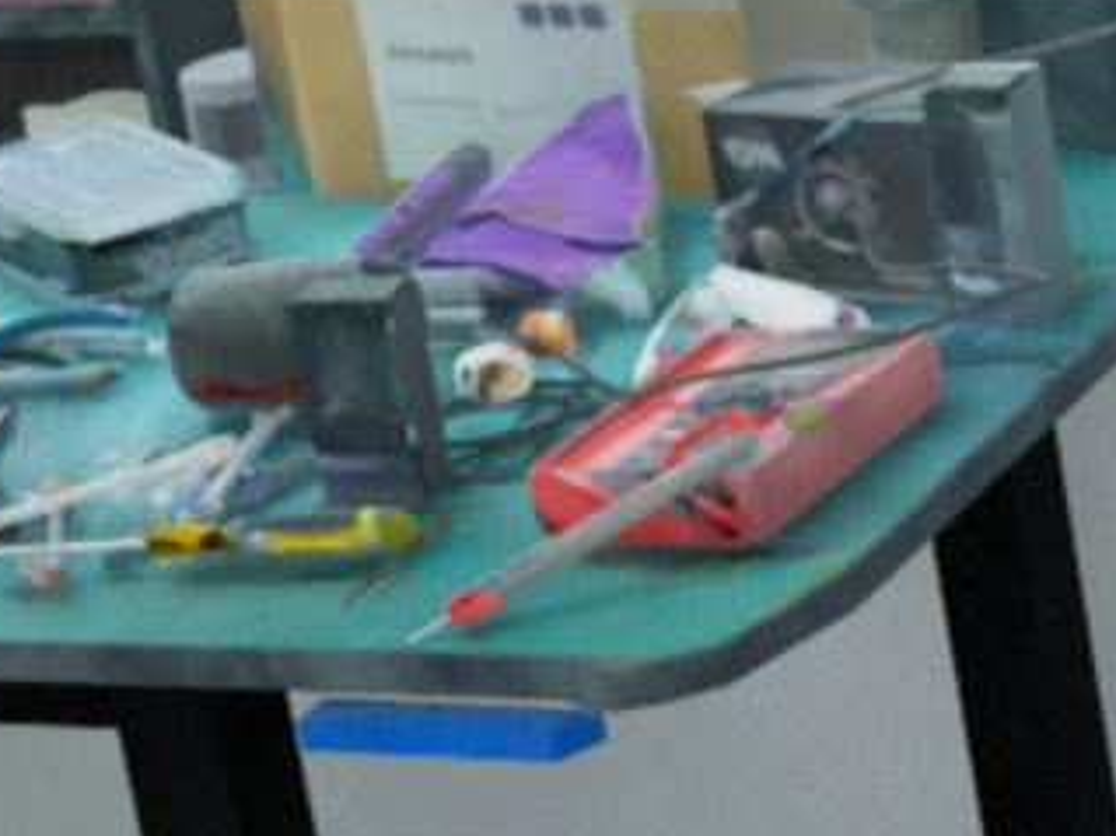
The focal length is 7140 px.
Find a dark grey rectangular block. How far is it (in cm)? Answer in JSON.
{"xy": [362, 365], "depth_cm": 292.6}
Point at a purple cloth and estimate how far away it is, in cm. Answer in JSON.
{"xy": [613, 194], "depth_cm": 322.6}
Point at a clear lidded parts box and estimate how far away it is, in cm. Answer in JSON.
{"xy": [134, 243], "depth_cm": 326.4}
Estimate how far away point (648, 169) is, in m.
3.25
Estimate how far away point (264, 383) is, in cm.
306.7
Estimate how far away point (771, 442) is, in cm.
286.5
